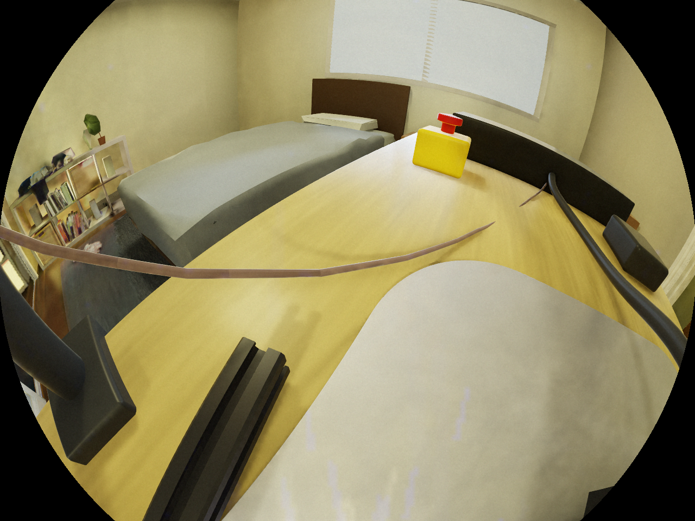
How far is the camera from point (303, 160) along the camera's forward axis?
3.663 ft

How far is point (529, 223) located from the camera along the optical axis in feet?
0.804

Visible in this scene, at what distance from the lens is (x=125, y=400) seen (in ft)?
0.216

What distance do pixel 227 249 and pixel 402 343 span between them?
13.9cm

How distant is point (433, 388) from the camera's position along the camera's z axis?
95mm

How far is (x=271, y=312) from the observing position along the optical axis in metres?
0.129

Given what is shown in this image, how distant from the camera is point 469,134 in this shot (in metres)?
0.398

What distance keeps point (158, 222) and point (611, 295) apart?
3.864ft

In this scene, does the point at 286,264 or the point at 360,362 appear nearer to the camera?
the point at 360,362

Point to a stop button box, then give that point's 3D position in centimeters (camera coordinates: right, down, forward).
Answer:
(449,152), at (14.7, -15.6, 30.2)

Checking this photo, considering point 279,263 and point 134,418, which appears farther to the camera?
point 279,263

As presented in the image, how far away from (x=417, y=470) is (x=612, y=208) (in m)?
0.622

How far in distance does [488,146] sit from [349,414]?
1.681ft

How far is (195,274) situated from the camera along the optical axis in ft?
0.240

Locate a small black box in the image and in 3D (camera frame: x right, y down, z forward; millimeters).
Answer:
(617, 240), at (450, -34, 217)

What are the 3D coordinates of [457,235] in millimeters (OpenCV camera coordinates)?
(101, -22, 203)

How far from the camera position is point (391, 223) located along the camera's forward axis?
20.8 centimetres

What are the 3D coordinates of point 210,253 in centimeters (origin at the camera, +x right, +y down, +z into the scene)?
(-10.3, -0.5, 16.2)

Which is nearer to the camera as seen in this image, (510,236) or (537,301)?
(537,301)
